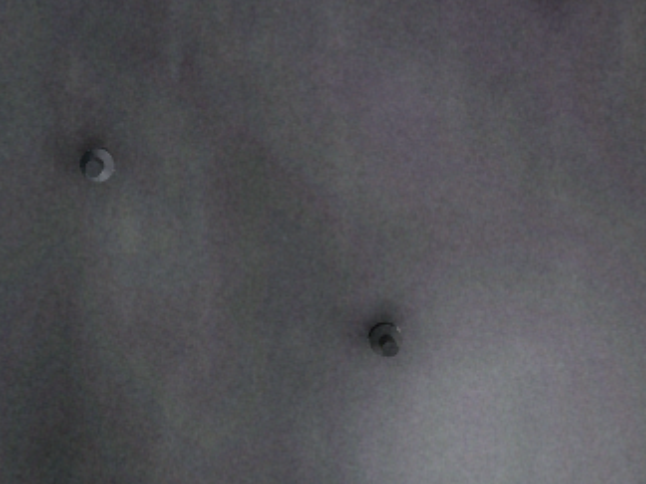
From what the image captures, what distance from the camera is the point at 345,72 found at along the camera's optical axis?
0.215m

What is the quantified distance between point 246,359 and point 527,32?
0.105 m

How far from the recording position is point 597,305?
0.236 metres

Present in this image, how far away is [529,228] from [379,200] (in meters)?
0.037

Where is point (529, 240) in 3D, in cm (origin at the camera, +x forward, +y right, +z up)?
(23.0, 5.0, 0.1)

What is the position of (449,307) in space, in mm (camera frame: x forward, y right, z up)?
(232, 31, -16)

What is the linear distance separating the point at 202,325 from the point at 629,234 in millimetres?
107

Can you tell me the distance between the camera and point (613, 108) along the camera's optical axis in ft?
0.735

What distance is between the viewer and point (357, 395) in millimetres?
235

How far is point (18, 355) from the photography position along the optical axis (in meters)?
0.224

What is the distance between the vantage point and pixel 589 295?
0.770ft

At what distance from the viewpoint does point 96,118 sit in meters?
0.212

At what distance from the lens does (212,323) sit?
0.227 meters

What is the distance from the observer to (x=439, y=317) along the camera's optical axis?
23.2 centimetres

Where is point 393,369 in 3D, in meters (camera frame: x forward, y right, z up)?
(0.235, 0.017, -0.031)
